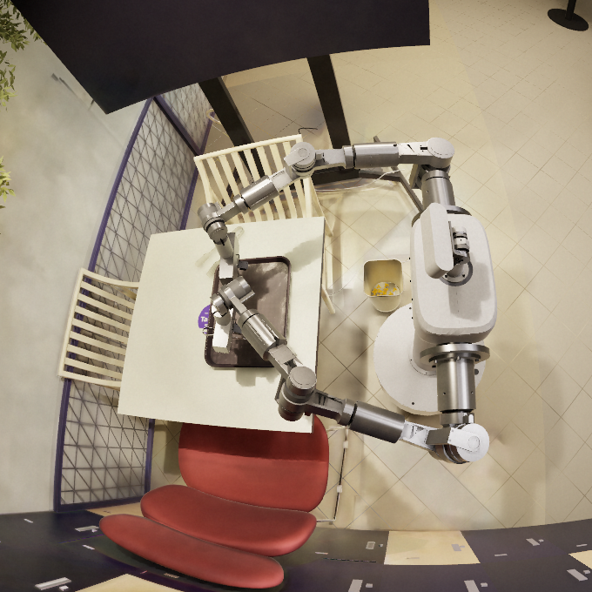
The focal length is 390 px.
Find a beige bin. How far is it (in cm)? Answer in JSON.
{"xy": [393, 265], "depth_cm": 191.5}
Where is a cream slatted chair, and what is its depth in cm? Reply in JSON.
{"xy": [266, 167], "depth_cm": 169.1}
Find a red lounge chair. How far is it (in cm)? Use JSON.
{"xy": [211, 526], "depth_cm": 120.5}
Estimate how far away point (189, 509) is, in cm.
128.9
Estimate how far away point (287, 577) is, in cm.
105.4
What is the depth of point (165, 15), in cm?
97.3
